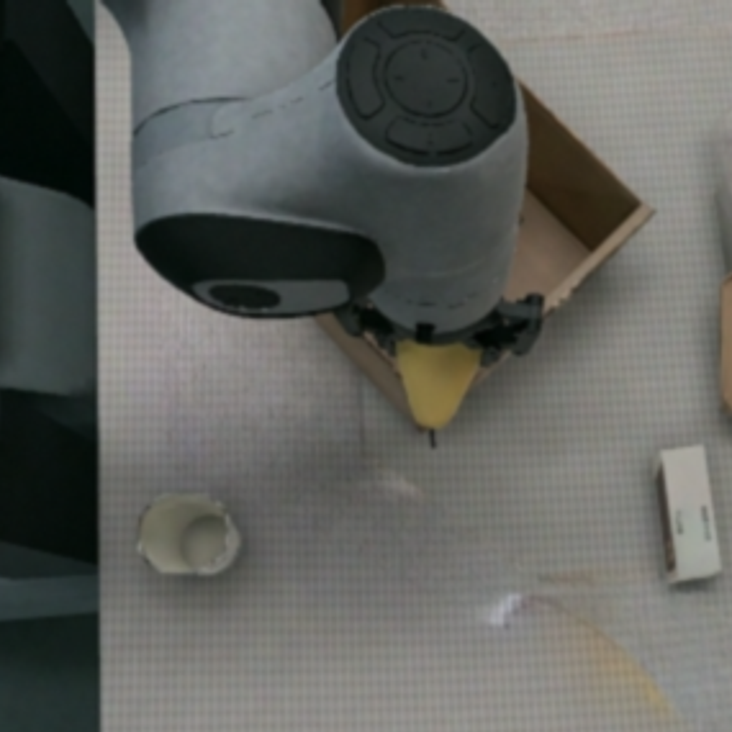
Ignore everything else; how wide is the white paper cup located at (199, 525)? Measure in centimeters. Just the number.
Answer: 7.9
